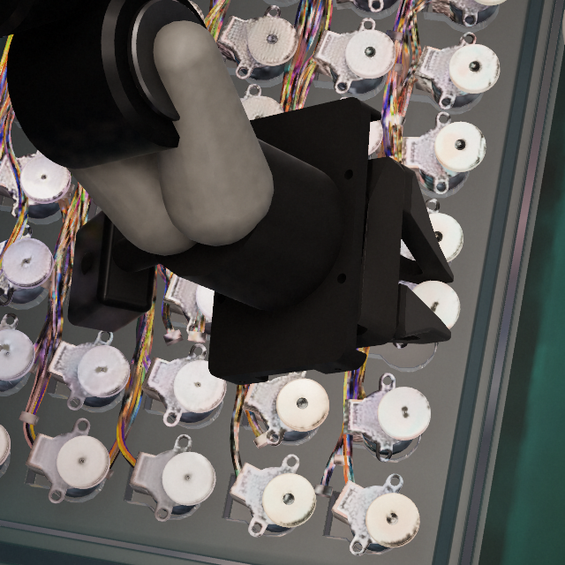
**Which one is deeper in the image, the stepper motor at (368, 422) or the spot at (109, 176)?**
The stepper motor at (368, 422)

**I'm trying to figure out if the spot at (181, 406) or the spot at (124, 79) is closer to the camera. Which?**
The spot at (124, 79)

**How far into the scene is the spot at (44, 174), counting from the camera? Report lengths in millimeters.**
Approximately 906mm

**Find the difference in distance from the camera, the spot at (483, 86) versus the spot at (159, 86). Report lengths in millimeters.**
Approximately 210mm

**Camera-to-spot at (302, 168) range? Report lengths in millimeters.**
Approximately 754mm

